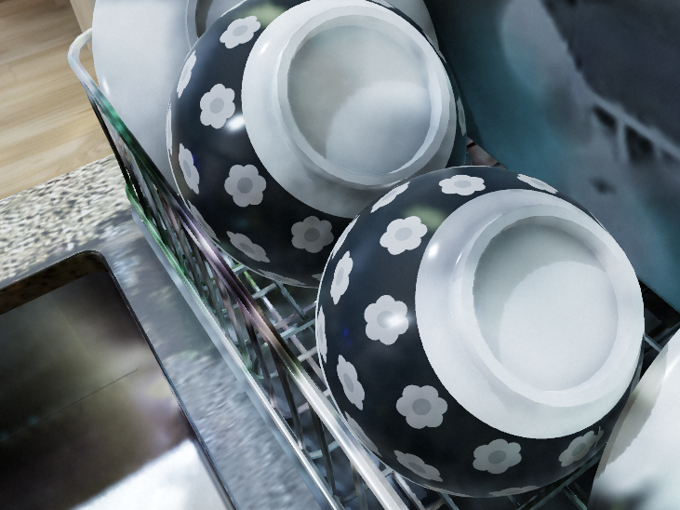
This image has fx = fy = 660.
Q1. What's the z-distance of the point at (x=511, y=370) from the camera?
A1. 8.5 in

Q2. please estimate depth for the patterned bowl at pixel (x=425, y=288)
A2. 8.7 in

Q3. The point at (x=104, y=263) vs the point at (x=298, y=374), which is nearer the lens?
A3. the point at (x=298, y=374)

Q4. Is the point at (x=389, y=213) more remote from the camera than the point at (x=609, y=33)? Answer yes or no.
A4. no

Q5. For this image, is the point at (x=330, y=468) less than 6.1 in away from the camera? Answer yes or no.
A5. no

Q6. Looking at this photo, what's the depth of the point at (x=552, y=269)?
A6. 9.0 in

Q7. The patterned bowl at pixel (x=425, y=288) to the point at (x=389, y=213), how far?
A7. 1.5 in

